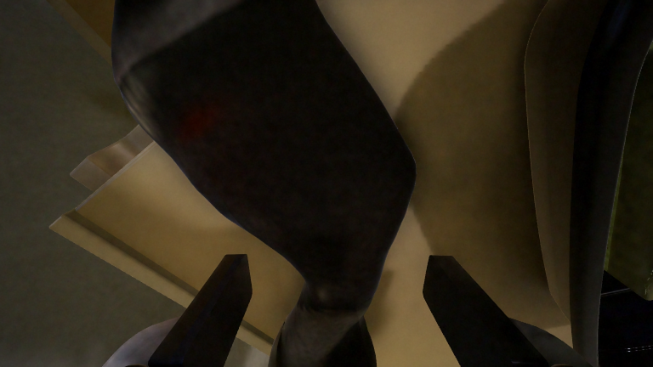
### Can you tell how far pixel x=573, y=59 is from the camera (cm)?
4.8 centimeters

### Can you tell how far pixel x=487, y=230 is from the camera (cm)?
10.7 centimeters

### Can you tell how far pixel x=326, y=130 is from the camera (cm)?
6.0 centimeters

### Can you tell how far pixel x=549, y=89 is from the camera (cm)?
5.8 centimeters

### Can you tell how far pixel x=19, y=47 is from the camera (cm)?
19.5 centimeters

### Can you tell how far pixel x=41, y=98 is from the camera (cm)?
19.3 centimeters

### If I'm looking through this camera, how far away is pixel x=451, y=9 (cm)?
6.2 centimeters

